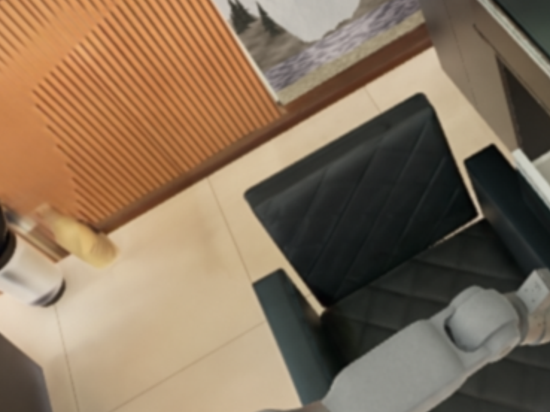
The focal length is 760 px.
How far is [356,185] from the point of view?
166.8 centimetres

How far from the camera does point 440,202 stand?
68.95 inches

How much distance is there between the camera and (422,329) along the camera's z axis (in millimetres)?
1011

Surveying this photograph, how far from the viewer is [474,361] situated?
99.4cm

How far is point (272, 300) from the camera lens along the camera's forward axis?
169.2 cm

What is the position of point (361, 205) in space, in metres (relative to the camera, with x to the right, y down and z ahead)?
(0.195, -0.002, 1.697)

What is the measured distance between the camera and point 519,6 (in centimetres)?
149.5

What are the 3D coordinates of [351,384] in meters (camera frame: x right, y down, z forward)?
(0.099, 0.228, 0.981)

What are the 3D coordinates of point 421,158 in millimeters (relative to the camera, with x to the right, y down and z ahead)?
(326, -104, 1667)

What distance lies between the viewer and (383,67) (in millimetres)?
2885

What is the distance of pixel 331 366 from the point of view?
1.620 metres

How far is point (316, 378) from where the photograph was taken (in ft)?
5.038
